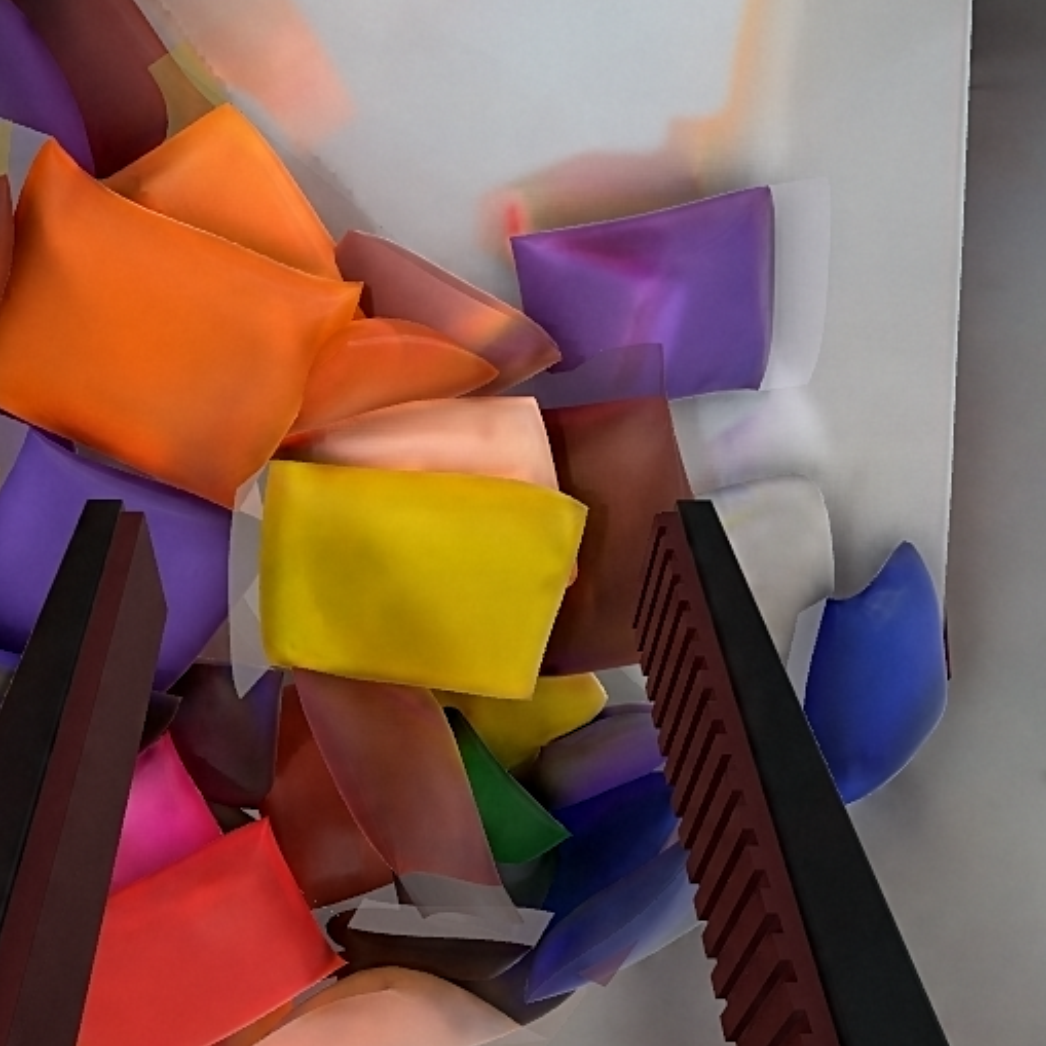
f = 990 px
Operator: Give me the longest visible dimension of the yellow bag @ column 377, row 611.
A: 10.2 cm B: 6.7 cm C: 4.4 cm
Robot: B
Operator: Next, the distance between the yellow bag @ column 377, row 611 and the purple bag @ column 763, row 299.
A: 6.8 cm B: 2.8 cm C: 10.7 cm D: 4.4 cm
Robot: C
